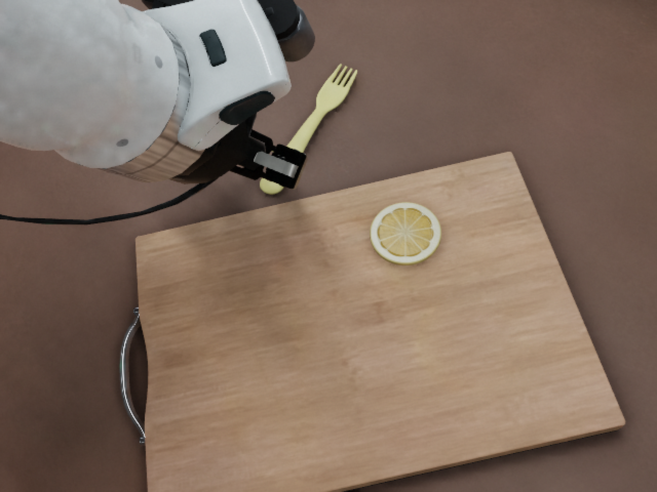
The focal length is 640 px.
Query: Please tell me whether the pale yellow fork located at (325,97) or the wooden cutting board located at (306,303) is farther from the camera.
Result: The pale yellow fork
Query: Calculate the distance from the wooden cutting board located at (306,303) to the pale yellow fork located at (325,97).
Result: 0.221 m
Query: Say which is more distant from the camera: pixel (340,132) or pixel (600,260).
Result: Pixel (340,132)
